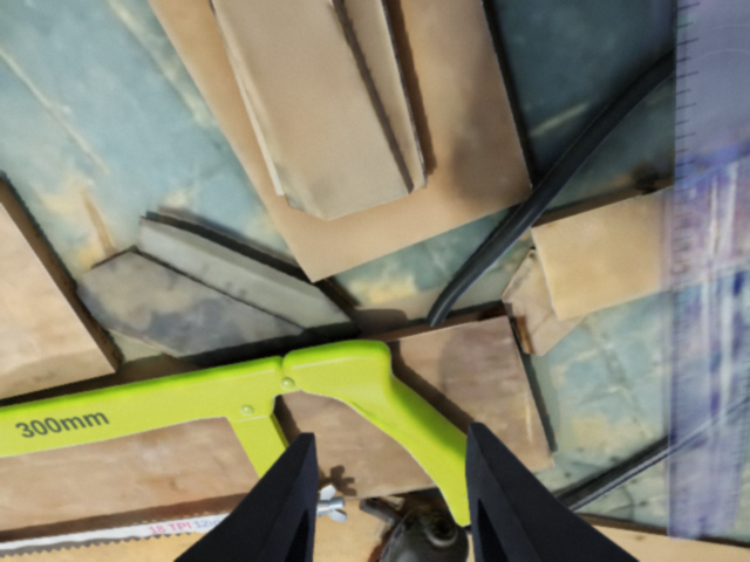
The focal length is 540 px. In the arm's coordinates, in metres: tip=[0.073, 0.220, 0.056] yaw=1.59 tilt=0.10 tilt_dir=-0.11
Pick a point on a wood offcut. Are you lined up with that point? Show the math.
Wood offcut: pixel (312, 62)
Going straight down, the gripper lands at: (390, 226)
Gap right in the image ≈ -0.023 m
Gap up in the image ≈ 0.062 m
Image right, in the arm's axes = (cos(yaw), sin(yaw)) = (cos(1.59), sin(1.59)) = (-0.019, 1.000)
Image up, in the arm's axes = (-sin(yaw), cos(yaw)) = (-1.000, -0.019)
Move = gap right × image right + gap up × image up = -0.023 × (-0.019, 1.000) + 0.062 × (-1.000, -0.019) = (-0.062, -0.024) m
Goal = tip + move = (0.073, 0.220) + (-0.062, -0.024) = (0.011, 0.196) m
Length of the move = √((-0.062)² + (-0.024)²) = 0.066 m
Lined up (within 0.02 m)? 0.066 ≥ 0.02, so no
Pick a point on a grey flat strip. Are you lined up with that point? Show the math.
Grey flat strip: pixel (313, 314)
Going straight down, the gripper lands at: (390, 226)
Gap right in the image ≈ -0.034 m
Gap up in the image ≈ -0.042 m
Image right, in the arm's axes = (cos(yaw), sin(yaw)) = (cos(1.59), sin(1.59)) = (-0.019, 1.000)
Image up, in the arm's axes = (-sin(yaw), cos(yaw)) = (-1.000, -0.019)
Move = gap right × image right + gap up × image up = -0.034 × (-0.019, 1.000) + (-0.042) × (-1.000, -0.019) = (0.043, -0.033) m
Goal = tip + move = (0.073, 0.220) + (0.043, -0.033) = (0.116, 0.187) m
Length of the move = √(0.043² + (-0.033)²) = 0.054 m
Lined up (within 0.02 m)? 0.054 ≥ 0.02, so no
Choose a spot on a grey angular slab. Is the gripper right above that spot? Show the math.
Grey angular slab: pixel (124, 290)
Going straight down, the gripper lands at: (390, 226)
Gap right in the image ≈ -0.113 m
Gap up in the image ≈ -0.030 m
Image right, in the arm's axes = (cos(yaw), sin(yaw)) = (cos(1.59), sin(1.59)) = (-0.019, 1.000)
Image up, in the arm's axes = (-sin(yaw), cos(yaw)) = (-1.000, -0.019)
Move = gap right × image right + gap up × image up = -0.113 × (-0.019, 1.000) + (-0.030) × (-1.000, -0.019) = (0.032, -0.112) m
Goal = tip + move = (0.073, 0.220) + (0.032, -0.112) = (0.105, 0.108) m
Length of the move = √(0.032² + (-0.112)²) = 0.116 m
Lined up (within 0.02 m)? 0.116 ≥ 0.02, so no
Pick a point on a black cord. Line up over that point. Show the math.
Black cord: pixel (560, 171)
Going straight down, the gripper lands at: (390, 226)
Gap right in the image ≈ 0.057 m
Gap up in the image ≈ 0.024 m
Image right, in the arm's axes = (cos(yaw), sin(yaw)) = (cos(1.59), sin(1.59)) = (-0.019, 1.000)
Image up, in the arm's axes = (-sin(yaw), cos(yaw)) = (-1.000, -0.019)
Move = gap right × image right + gap up × image up = 0.057 × (-0.019, 1.000) + 0.024 × (-1.000, -0.019) = (-0.025, 0.057) m
Goal = tip + move = (0.073, 0.220) + (-0.025, 0.057) = (0.048, 0.277) m
Length of the move = √((-0.025)² + 0.057²) = 0.062 m
Lined up before moving (within 0.02 m)? 0.062 ≥ 0.02, so no
